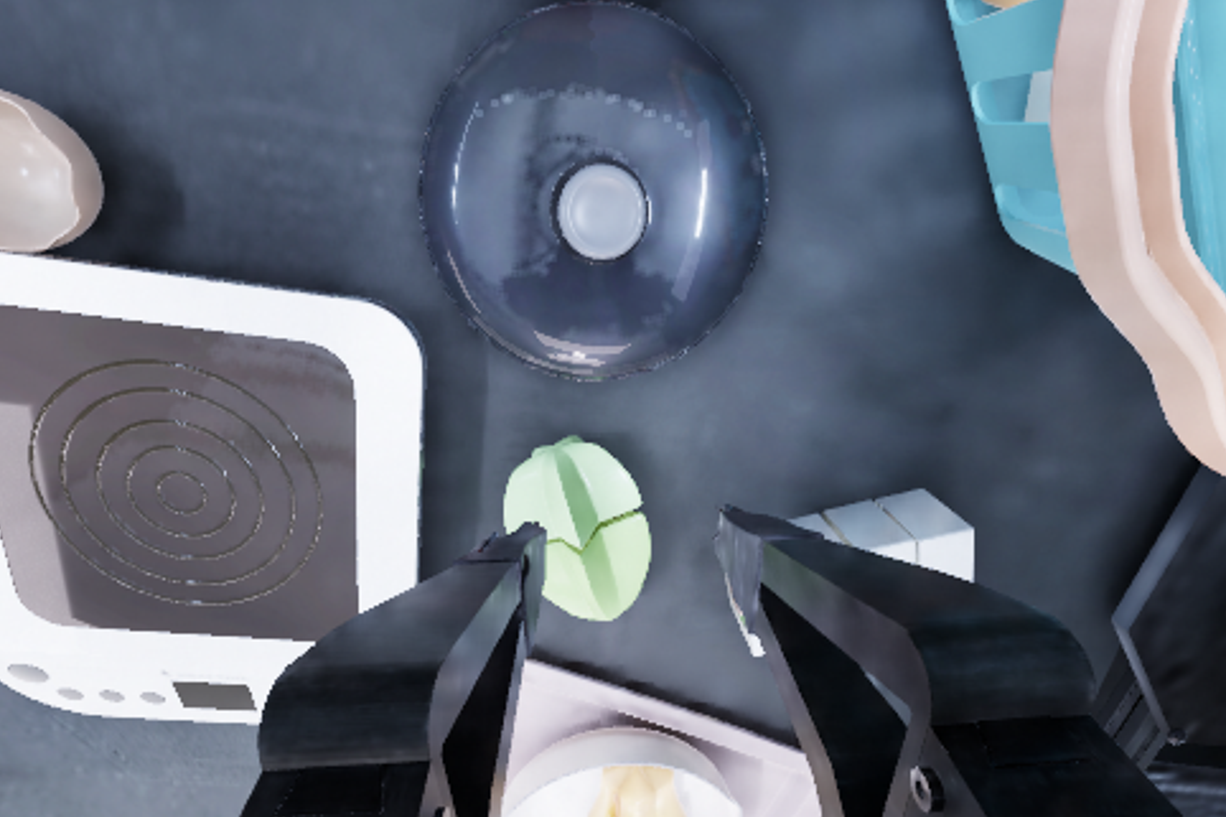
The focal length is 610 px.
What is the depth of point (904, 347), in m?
0.234
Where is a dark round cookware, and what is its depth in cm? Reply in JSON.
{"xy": [545, 209], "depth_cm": 19.1}
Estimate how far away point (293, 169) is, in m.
0.194
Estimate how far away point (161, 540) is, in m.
0.206
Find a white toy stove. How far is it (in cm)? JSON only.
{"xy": [141, 411], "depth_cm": 18.8}
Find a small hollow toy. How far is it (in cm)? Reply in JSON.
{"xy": [24, 166], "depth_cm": 18.5}
